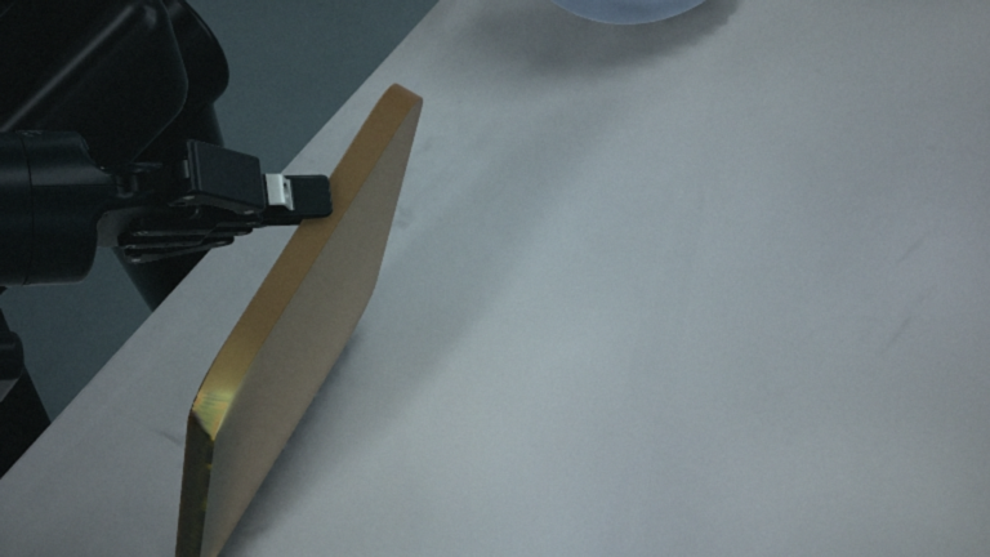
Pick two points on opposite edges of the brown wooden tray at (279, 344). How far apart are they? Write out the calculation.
Actual size ≈ 25.3 cm
Edge pixels: (177, 520), (417, 125)
Apparent size = √((417 - 177)² + (520 - 125)²) = 462 px
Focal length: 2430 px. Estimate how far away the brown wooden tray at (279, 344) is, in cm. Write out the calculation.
Distance from the camera = focal length × actual size / apparent size = 2430 × 25.3 / 462 = 133.1 cm
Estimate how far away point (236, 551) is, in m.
1.481
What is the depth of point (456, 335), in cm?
155.7
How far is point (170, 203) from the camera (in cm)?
116.3
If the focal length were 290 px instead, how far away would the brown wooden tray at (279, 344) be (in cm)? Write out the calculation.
Distance from the camera = focal length × actual size / apparent size = 290 × 25.3 / 462 = 15.9 cm
